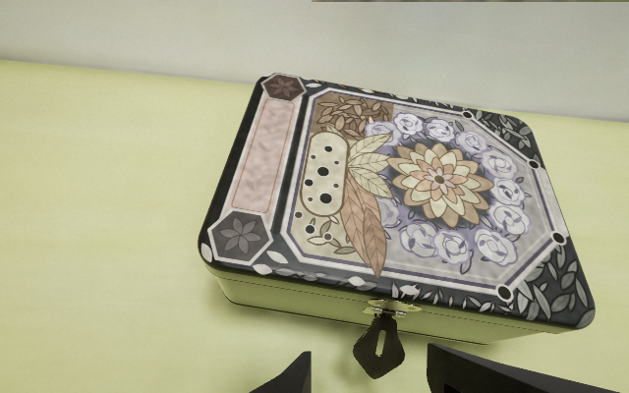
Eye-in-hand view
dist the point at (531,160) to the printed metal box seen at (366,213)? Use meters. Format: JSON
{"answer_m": 0.107}

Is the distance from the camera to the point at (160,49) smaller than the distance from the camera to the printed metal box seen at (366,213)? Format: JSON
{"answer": false}

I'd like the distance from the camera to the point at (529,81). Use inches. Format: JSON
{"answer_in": 11.0}

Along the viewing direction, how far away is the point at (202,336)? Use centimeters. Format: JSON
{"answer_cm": 16.5}

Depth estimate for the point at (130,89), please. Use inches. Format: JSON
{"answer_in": 10.2}

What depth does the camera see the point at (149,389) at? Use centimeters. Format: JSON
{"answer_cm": 15.0}

